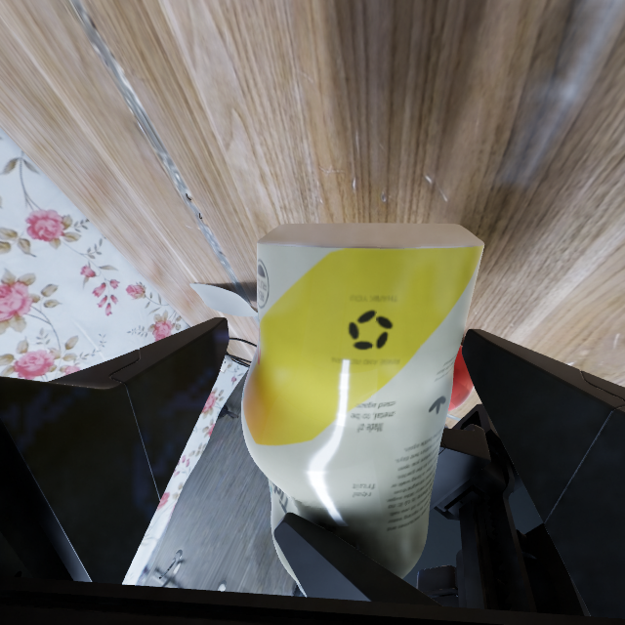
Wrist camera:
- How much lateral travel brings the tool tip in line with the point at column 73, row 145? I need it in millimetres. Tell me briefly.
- Best guess: 289 millimeters to the left.
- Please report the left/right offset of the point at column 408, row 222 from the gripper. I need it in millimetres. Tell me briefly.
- Best guess: 56 millimeters to the right.
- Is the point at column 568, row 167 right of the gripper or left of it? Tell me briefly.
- Right!
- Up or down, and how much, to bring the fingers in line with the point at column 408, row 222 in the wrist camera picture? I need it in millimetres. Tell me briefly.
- 19 millimeters up in the tool frame.
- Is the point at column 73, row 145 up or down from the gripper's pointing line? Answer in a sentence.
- Move up.
